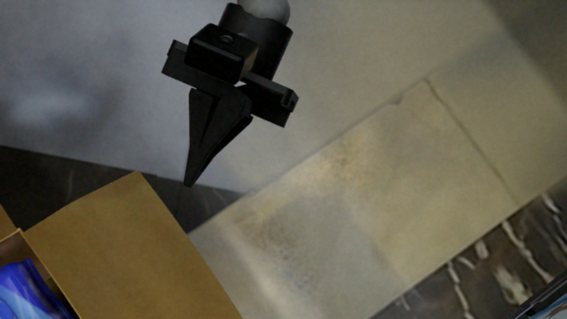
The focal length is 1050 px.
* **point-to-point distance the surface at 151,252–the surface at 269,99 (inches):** 8.4
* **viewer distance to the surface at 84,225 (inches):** 37.5
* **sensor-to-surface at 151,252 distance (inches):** 38.2
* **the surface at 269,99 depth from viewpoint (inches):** 33.4
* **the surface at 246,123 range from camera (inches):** 33.5
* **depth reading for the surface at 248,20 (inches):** 31.8
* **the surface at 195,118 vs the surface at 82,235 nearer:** surface at 195,118
